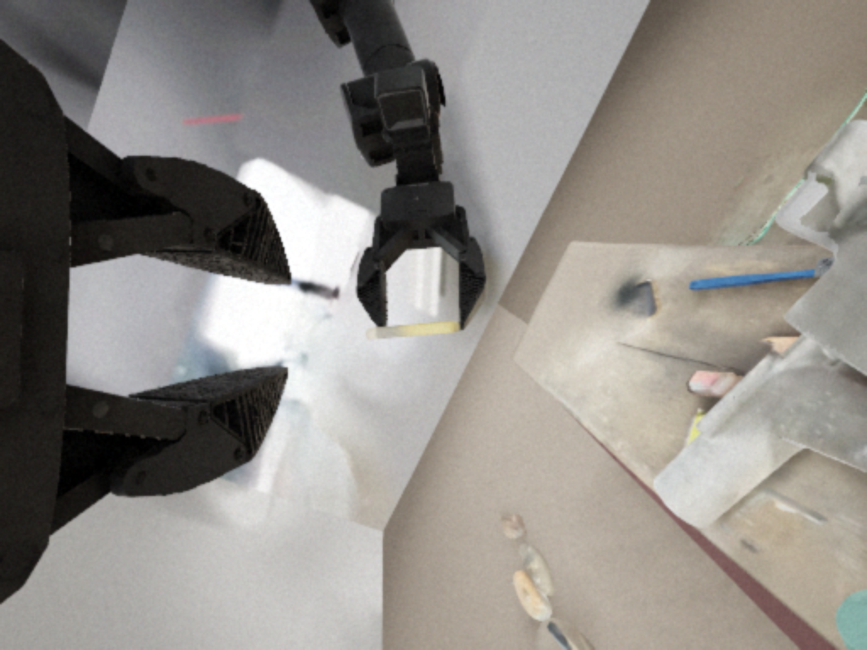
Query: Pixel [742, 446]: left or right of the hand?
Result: Right
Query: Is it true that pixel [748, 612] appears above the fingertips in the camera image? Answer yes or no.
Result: No
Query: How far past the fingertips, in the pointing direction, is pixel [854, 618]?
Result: About 0.7 centimeters
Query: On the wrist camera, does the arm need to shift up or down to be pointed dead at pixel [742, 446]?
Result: Down
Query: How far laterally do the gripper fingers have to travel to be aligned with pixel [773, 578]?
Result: Right: 30.3 centimeters
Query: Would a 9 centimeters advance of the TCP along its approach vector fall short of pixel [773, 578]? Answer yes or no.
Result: Yes
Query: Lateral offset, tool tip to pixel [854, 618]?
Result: Right: 24.3 centimeters
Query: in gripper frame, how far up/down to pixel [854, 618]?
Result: Down: 12.0 centimeters
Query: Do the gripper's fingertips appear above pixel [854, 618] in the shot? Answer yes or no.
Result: Yes
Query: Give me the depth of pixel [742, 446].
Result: About 32.5 centimeters
